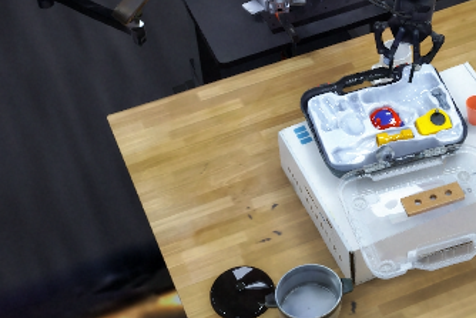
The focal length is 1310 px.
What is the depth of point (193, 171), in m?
2.652
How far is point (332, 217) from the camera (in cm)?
242.3
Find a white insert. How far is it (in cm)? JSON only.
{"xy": [352, 114], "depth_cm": 253.8}
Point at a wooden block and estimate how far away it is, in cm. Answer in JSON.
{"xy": [429, 194], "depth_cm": 243.3}
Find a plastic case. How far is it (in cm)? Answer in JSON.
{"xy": [374, 227], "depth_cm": 239.9}
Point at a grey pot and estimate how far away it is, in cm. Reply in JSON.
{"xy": [311, 305], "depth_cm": 242.4}
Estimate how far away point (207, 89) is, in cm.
280.7
